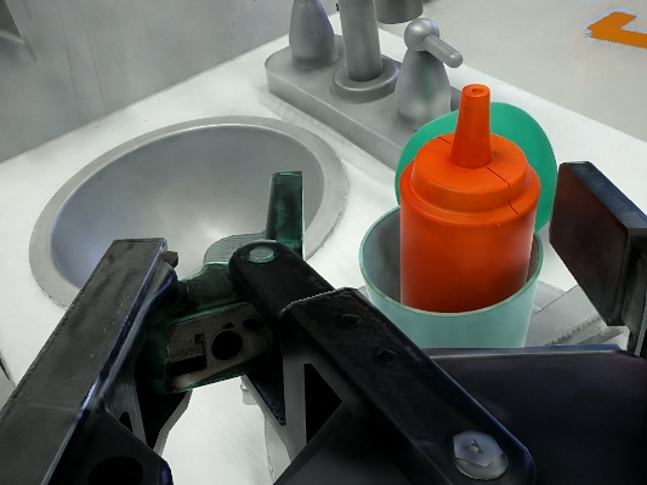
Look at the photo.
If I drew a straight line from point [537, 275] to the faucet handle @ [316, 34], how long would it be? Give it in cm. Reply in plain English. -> From point [537, 275] to the faucet handle @ [316, 34] it is 27 centimeters.
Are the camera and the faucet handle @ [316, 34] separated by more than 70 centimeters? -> Nope
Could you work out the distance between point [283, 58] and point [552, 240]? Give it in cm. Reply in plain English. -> The distance separating point [283, 58] and point [552, 240] is roughly 30 centimeters.
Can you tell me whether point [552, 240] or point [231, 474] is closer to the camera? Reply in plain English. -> Between point [552, 240] and point [231, 474], the lens is nearest to point [552, 240].
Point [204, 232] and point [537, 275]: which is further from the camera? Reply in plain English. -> Of the pair point [204, 232] and point [537, 275], the one farther out is point [204, 232].
